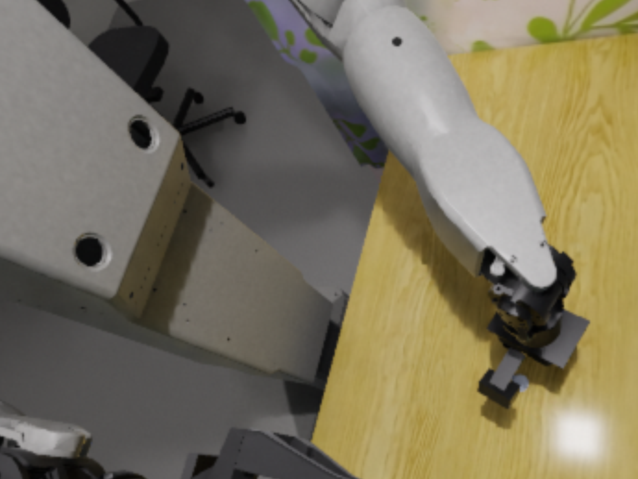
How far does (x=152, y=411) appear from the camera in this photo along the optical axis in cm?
183.8

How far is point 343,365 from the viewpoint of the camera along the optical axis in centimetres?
72.0

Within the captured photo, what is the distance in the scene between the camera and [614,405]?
19.35 inches

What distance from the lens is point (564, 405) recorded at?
52.2 centimetres

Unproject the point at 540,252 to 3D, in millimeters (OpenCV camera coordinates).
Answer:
(199, 17, 360)

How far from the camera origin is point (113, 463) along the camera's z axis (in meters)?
1.804

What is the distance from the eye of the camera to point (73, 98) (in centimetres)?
42.5

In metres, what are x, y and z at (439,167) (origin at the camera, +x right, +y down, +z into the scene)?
(0.122, -0.057, 0.420)

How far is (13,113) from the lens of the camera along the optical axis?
39.0 cm

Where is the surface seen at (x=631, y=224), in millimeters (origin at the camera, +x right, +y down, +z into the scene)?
(478, -14, 601)

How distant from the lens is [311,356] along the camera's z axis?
2.650 feet

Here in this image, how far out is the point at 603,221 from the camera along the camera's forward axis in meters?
0.625
